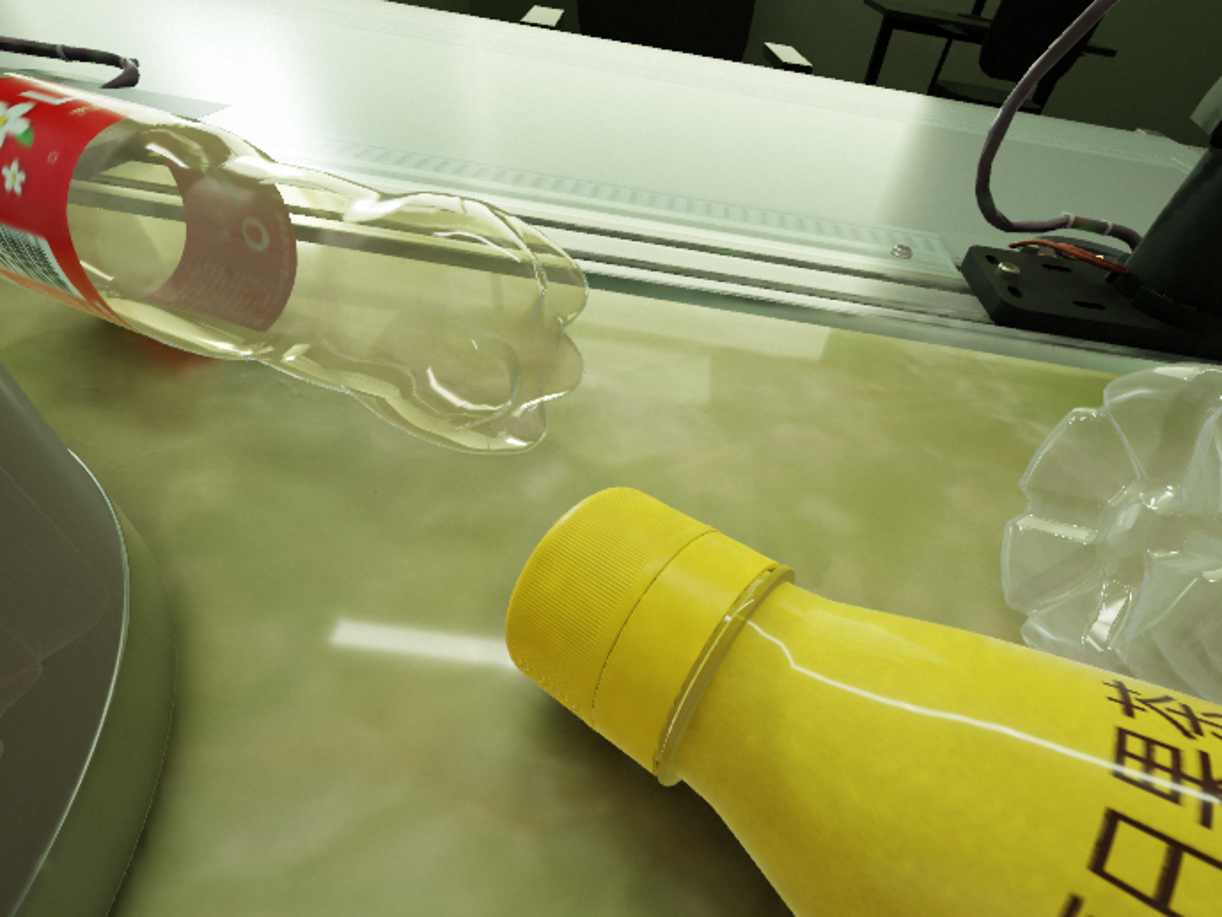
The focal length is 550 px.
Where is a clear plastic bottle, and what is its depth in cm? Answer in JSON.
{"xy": [476, 364], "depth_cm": 11.8}
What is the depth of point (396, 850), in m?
0.091
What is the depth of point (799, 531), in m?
0.152
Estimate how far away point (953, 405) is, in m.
0.205
